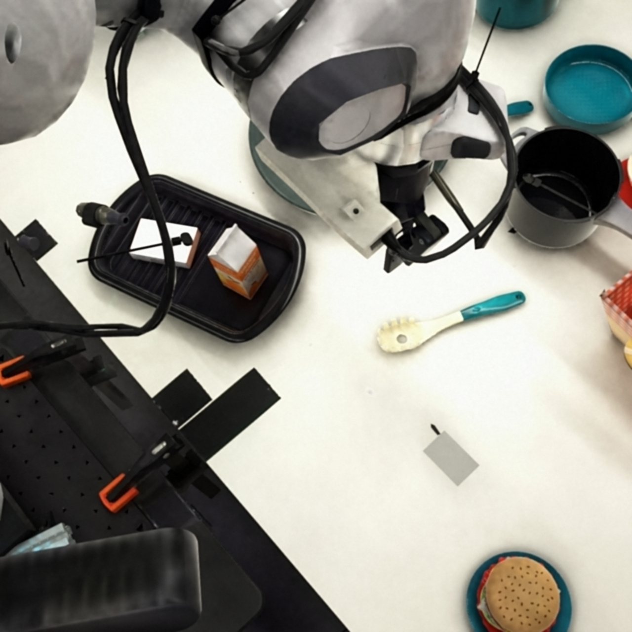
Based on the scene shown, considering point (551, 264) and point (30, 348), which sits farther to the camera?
point (30, 348)

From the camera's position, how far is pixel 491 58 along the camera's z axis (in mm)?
1063

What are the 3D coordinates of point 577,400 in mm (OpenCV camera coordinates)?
(273, 89, 891)

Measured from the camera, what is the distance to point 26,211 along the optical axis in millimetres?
1067

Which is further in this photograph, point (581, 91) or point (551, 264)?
point (581, 91)

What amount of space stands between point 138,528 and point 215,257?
308 millimetres

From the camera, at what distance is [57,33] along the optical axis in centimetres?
39.4

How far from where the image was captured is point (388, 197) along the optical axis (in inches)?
28.21

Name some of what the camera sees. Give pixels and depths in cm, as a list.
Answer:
- pasta server (425,328): 93.6 cm
- toy burger (528,601): 76.2 cm
- toy juice carton (235,251): 90.6 cm

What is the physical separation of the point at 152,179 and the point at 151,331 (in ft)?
0.616

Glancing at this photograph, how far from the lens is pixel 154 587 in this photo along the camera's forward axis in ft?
1.160

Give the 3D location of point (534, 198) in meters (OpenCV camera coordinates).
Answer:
(0.250, -0.135, 0.974)

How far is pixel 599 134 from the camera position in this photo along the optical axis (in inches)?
39.34

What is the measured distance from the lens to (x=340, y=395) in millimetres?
926

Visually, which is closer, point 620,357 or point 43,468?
point 620,357

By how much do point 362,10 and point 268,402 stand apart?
498mm

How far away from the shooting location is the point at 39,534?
0.910 metres

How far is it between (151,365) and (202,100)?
1.178 feet
